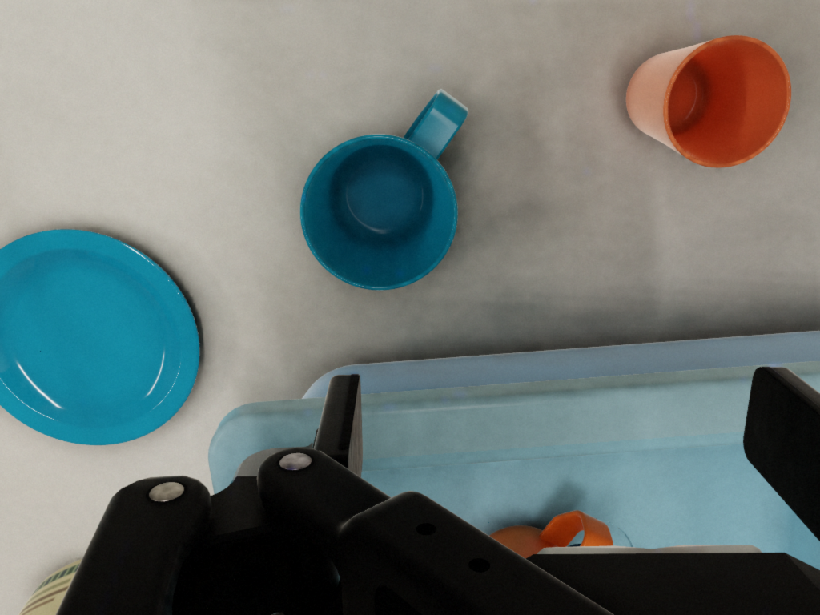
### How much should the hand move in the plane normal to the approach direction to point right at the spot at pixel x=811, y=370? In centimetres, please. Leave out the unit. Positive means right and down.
(10.1, 2.3)

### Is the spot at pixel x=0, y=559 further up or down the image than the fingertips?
down

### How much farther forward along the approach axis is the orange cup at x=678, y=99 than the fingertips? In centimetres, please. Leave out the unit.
13.8

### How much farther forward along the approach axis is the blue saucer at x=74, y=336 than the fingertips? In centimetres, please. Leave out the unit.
13.6

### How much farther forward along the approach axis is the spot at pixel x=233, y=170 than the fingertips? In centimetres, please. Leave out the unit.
14.0

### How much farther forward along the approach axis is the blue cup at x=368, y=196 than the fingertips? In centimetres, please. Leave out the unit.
13.7

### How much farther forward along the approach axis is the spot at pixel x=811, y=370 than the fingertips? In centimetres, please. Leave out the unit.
6.1

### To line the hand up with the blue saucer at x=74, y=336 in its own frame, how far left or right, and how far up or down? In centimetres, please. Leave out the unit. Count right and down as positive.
(-17.4, 3.8)

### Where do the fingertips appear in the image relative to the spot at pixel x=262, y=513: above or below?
above

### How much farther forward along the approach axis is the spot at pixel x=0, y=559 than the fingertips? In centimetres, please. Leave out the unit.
14.1

